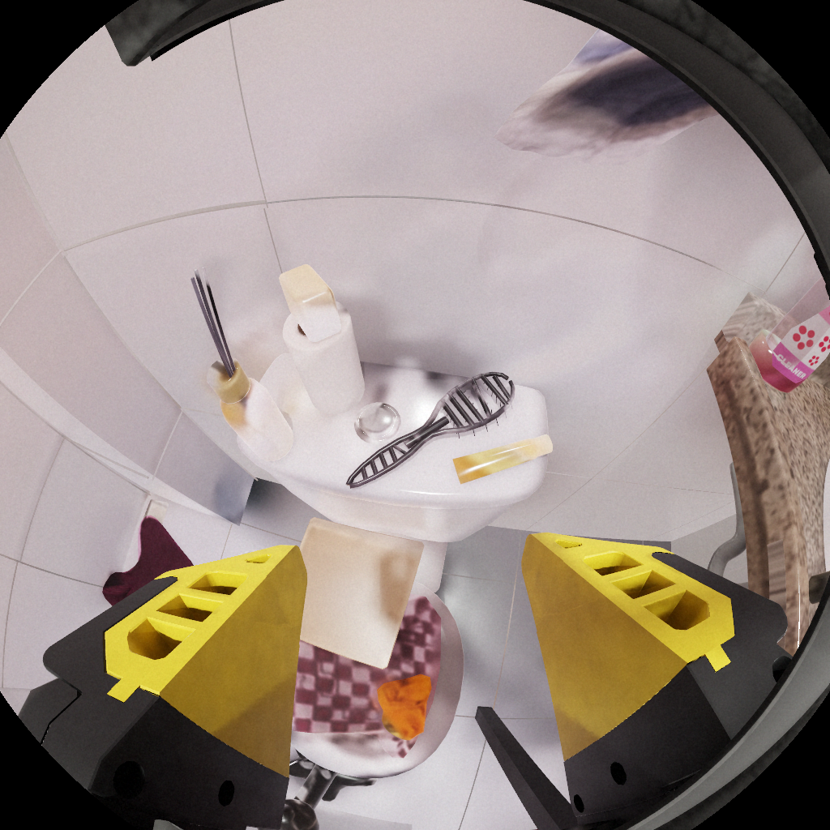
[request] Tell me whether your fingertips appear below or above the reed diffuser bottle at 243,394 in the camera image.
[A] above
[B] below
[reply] [B]
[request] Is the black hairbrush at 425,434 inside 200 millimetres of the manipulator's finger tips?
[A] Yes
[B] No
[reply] [B]
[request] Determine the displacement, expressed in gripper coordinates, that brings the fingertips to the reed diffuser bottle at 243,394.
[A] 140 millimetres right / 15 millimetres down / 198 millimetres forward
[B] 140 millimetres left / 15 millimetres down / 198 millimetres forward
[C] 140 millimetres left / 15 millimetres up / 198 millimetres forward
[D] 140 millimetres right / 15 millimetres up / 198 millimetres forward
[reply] [B]
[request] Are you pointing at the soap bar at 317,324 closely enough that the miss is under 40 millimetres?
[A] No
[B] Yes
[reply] [A]
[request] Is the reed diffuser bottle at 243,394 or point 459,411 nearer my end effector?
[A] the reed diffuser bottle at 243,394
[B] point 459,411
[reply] [A]
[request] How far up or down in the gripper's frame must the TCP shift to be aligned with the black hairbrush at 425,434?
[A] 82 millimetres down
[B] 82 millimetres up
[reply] [A]
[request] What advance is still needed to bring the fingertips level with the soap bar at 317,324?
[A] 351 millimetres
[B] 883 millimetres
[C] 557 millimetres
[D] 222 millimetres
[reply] [D]
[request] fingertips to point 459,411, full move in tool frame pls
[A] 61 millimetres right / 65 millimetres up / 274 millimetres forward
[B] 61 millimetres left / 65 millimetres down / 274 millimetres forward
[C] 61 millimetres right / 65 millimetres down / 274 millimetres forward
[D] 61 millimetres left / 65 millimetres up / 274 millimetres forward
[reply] [C]
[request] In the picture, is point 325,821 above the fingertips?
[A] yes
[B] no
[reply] [B]
